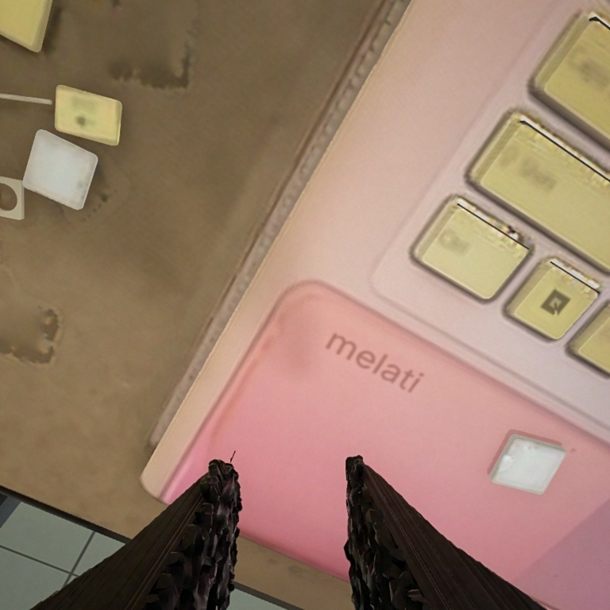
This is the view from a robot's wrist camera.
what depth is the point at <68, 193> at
It's 11.0 cm away.
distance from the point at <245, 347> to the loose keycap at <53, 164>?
Just about 6.3 cm.
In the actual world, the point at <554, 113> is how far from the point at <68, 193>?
The distance is about 10.8 cm.
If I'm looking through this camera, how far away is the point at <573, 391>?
Maybe 11.2 cm.
